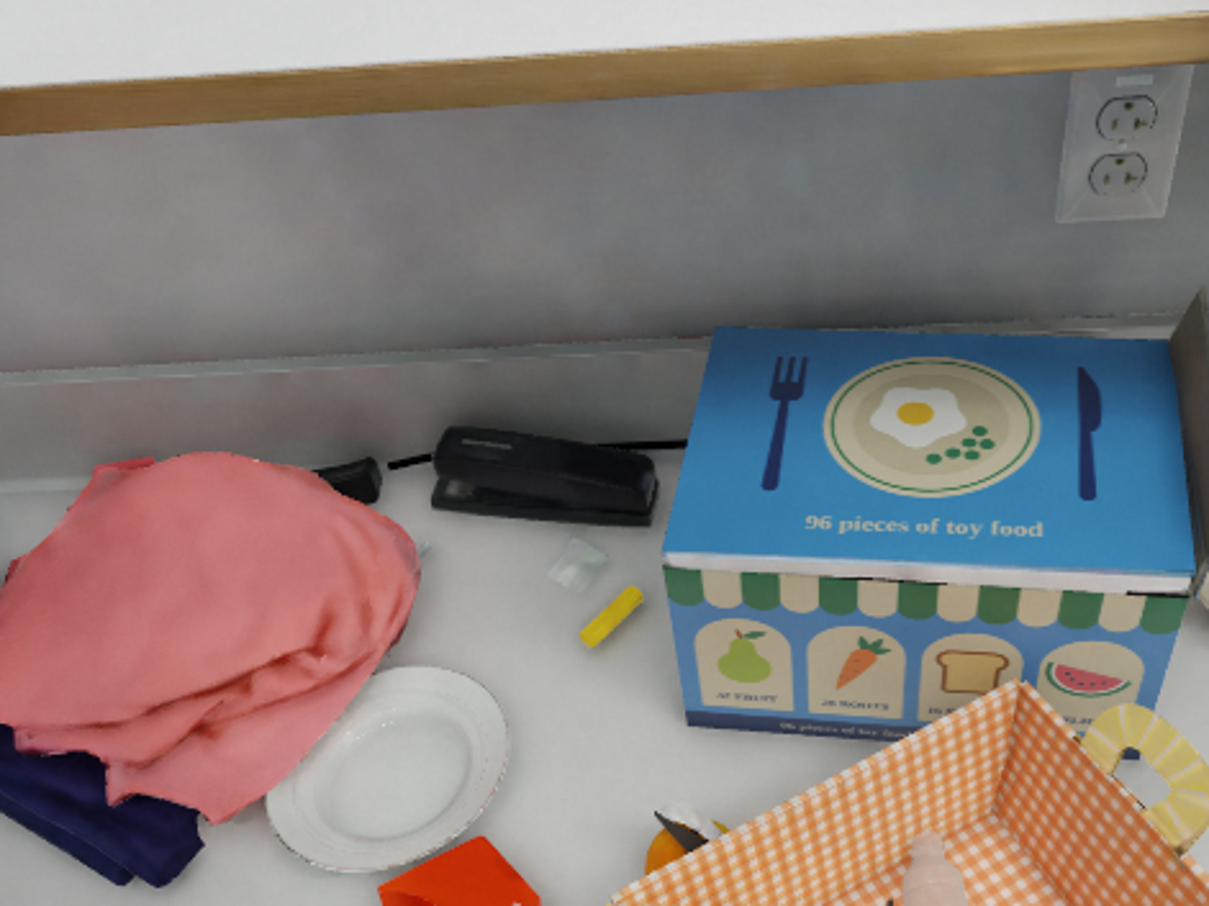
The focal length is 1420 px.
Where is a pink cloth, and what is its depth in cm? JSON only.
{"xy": [186, 694], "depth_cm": 90.8}
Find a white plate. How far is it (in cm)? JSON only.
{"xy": [352, 781], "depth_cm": 90.0}
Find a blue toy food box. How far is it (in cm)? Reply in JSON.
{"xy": [858, 601], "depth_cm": 78.6}
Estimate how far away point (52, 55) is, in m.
0.49
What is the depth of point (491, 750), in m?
0.89
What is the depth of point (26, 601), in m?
0.98
